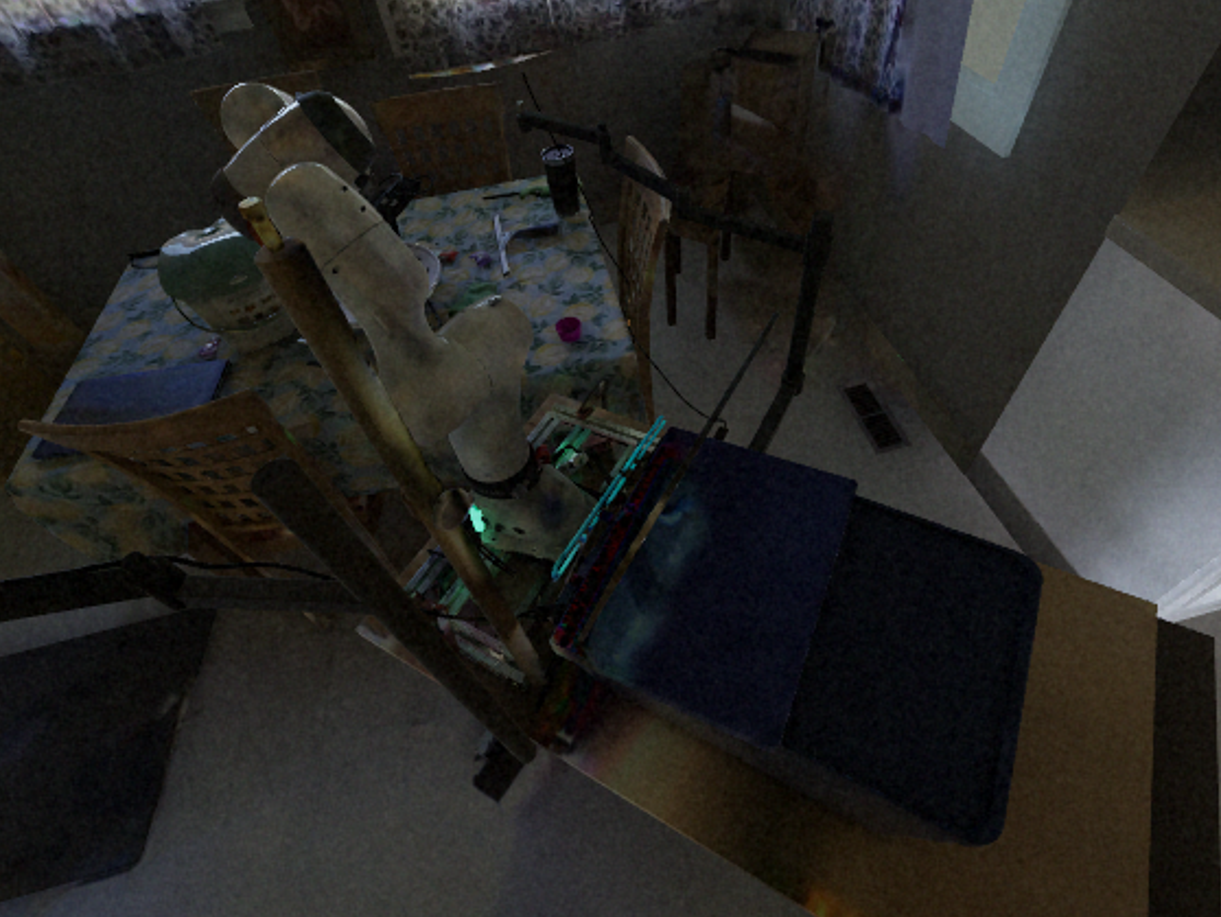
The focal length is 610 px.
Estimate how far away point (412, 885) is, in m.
1.423
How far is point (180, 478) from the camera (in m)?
1.312
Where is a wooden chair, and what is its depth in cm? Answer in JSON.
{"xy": [237, 416], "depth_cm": 111.7}
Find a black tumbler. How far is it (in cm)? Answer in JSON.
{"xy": [561, 189], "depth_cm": 166.2}
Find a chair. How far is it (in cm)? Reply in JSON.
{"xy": [388, 114], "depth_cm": 193.3}
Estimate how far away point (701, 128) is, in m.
2.265
